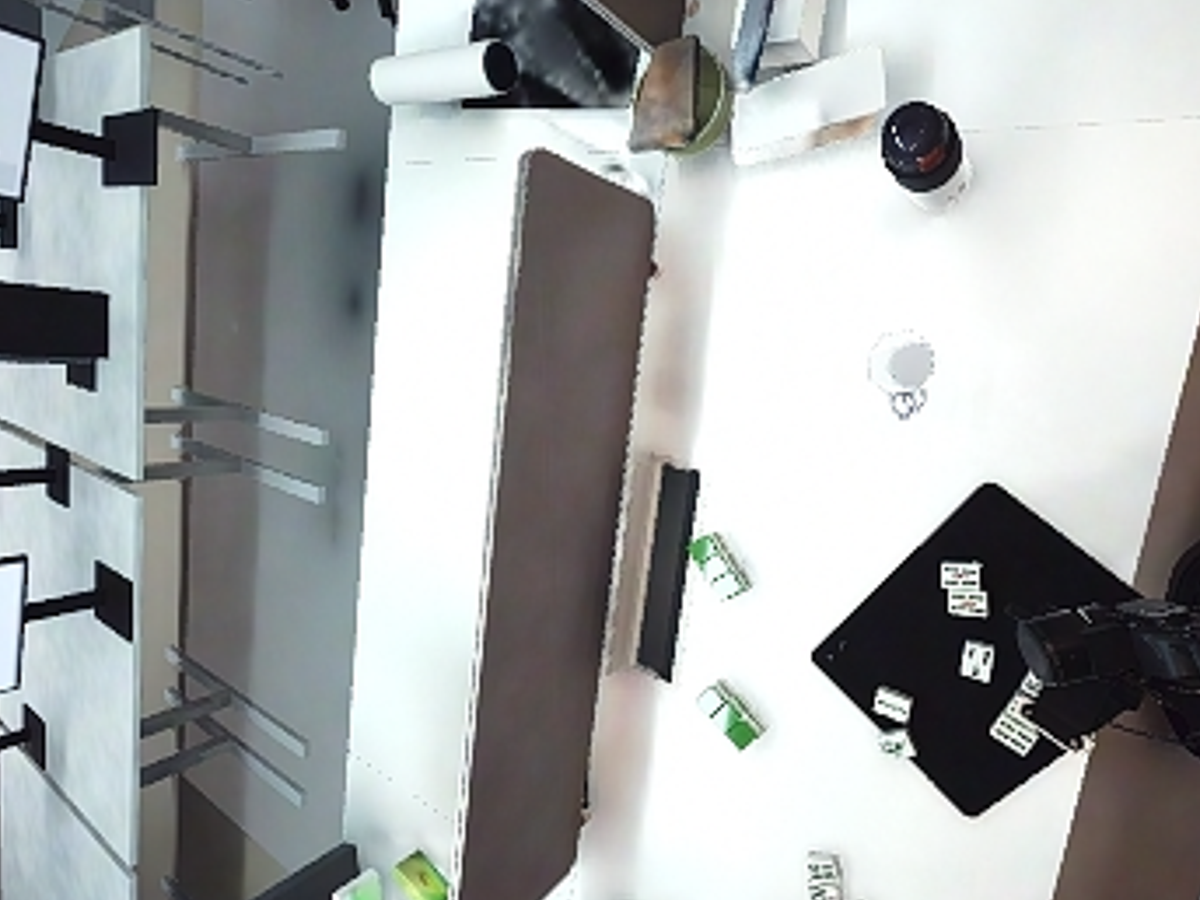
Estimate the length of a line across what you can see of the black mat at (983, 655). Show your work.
Actual span ≈ 32.8 cm
Opposite edges: (910, 729), (1085, 553)
Span in pixels = √((1085 - 910)² + (729 - 553)²) = 248 px
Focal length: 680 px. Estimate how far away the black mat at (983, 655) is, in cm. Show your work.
Distance from the camera = focal length × actual span / span in pixels = 680 × 32.8 / 248 = 89.9 cm
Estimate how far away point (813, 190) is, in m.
0.98
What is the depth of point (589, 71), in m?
1.17
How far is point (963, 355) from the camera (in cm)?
88.5
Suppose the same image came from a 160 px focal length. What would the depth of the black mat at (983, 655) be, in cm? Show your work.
Distance from the camera = focal length × actual span / span in pixels = 160 × 32.8 / 248 = 21.2 cm
